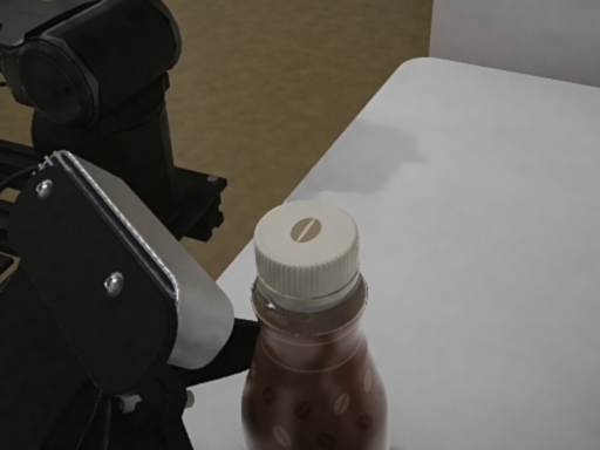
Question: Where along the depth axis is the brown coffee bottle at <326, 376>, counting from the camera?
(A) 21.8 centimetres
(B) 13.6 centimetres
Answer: (A) 21.8 centimetres

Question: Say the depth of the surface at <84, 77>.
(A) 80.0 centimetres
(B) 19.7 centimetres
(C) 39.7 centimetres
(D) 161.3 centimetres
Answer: (C) 39.7 centimetres

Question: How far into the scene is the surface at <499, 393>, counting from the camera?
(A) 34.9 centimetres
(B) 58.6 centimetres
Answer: (A) 34.9 centimetres

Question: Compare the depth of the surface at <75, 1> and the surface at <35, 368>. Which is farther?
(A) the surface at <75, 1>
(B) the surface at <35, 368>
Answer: (A) the surface at <75, 1>

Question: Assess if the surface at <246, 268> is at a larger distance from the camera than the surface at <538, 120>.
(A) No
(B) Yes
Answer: (A) No

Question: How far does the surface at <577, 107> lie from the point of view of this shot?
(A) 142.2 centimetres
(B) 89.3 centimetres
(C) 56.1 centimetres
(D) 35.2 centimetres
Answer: (C) 56.1 centimetres

